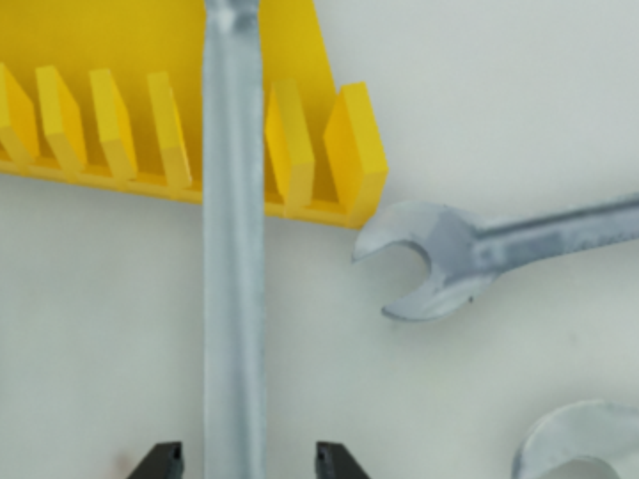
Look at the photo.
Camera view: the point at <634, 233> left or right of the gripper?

right

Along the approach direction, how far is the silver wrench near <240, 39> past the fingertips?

1.7 inches

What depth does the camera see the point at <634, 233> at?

5.3 inches

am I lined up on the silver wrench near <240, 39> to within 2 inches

yes

